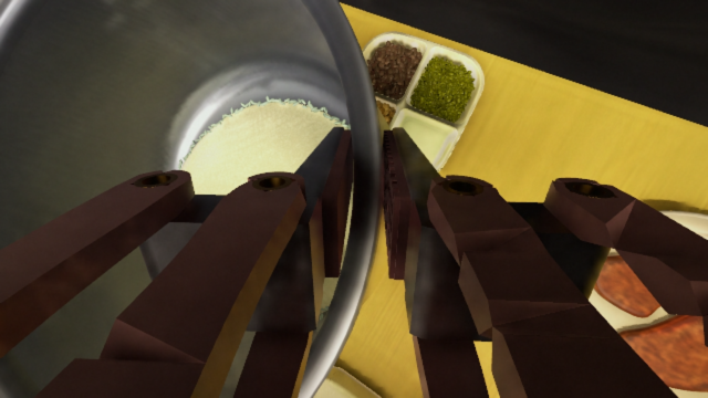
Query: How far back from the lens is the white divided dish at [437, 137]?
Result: 15.1 inches.
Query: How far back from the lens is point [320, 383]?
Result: 3.2 inches.
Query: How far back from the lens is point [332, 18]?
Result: 3.3 inches.
